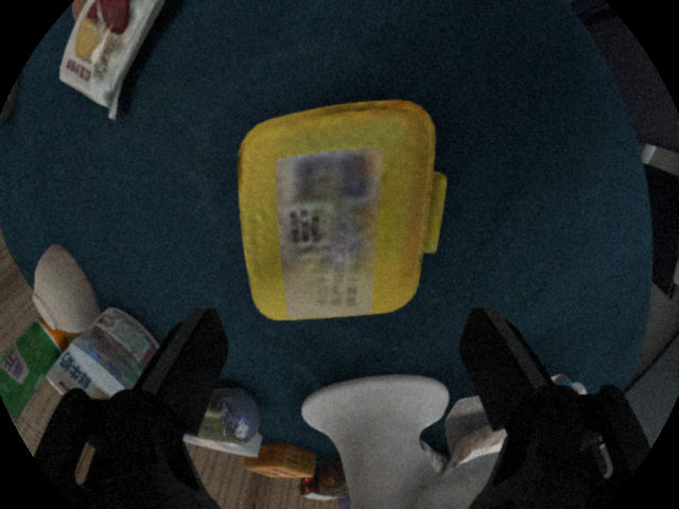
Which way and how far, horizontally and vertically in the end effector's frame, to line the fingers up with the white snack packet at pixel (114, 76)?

left: 140 millimetres; up: 120 millimetres

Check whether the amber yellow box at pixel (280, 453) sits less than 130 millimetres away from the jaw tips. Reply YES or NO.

NO

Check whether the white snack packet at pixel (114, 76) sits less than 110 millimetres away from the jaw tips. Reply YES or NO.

NO

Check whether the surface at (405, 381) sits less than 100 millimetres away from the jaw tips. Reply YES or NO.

NO

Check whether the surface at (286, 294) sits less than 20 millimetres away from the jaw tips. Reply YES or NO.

NO

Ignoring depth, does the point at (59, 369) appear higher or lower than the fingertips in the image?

lower

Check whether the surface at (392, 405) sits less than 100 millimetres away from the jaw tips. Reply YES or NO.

NO

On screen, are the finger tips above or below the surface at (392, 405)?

above

